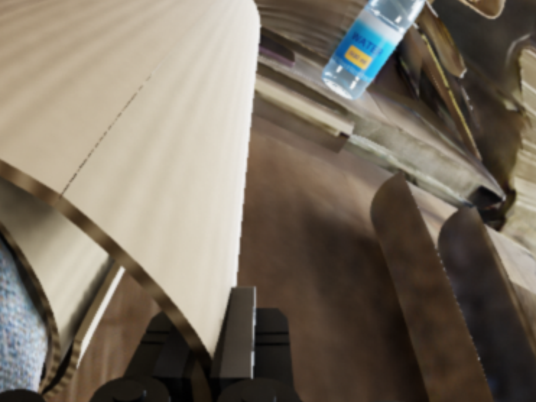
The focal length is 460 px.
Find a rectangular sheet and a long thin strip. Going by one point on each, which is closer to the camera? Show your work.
Rectangular sheet: pixel (87, 129), depth ≈ 7.0 cm
Long thin strip: pixel (337, 135), depth ≈ 57.5 cm
Compare the depths: 7.0 < 57.5
Closer: rectangular sheet
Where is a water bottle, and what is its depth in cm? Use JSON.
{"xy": [385, 3], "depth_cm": 51.8}
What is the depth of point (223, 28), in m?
0.195
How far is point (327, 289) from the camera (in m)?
0.361
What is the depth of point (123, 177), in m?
0.070
